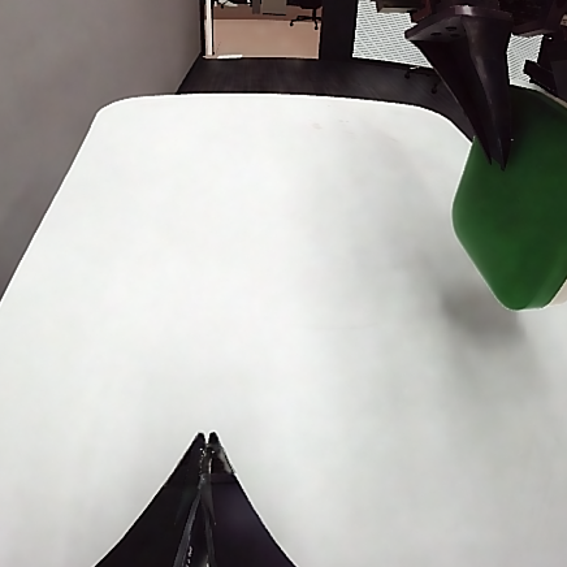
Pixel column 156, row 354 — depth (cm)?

19.5 cm

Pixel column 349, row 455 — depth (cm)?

16.6 cm

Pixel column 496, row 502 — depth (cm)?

15.0 cm

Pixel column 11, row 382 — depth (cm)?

17.0 cm

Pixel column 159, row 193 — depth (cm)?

29.7 cm

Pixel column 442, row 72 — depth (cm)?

16.7 cm

